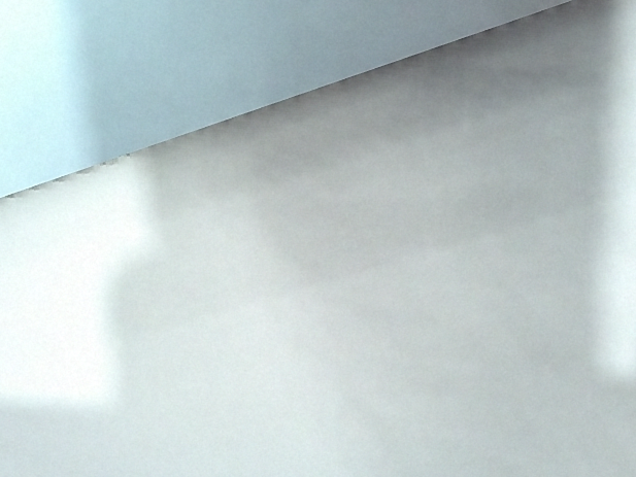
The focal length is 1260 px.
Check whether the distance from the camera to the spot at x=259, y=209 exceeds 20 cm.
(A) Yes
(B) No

(B)

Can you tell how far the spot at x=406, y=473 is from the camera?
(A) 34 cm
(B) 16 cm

(B)

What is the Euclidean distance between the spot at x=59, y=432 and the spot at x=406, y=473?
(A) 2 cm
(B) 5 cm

(B)

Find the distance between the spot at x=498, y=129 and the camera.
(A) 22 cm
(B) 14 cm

(B)

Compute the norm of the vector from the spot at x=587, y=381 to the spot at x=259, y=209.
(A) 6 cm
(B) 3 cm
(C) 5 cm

(C)

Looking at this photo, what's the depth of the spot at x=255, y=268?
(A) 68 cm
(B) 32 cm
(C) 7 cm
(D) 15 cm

(D)

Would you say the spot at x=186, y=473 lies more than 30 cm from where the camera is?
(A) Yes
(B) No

(B)

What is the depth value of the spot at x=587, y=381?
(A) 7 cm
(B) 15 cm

(B)

